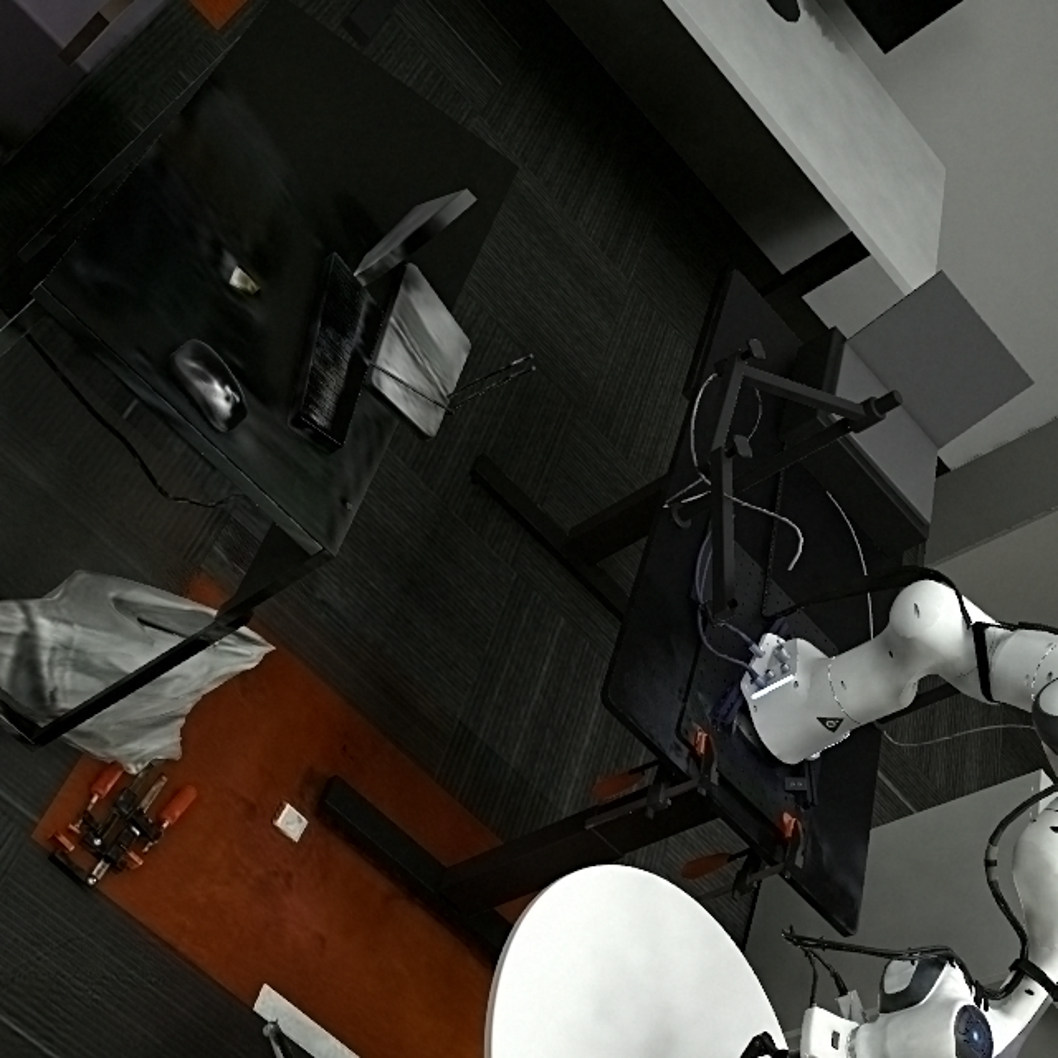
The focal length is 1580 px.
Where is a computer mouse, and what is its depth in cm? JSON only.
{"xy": [217, 397], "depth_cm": 189.0}
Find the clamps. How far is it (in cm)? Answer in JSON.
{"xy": [142, 825], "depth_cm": 246.1}
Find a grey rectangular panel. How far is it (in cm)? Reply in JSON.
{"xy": [926, 367], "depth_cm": 309.8}
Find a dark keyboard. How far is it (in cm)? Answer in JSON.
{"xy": [349, 314], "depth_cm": 214.1}
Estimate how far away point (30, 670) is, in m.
2.35
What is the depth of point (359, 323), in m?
2.15
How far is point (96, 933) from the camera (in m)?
2.36
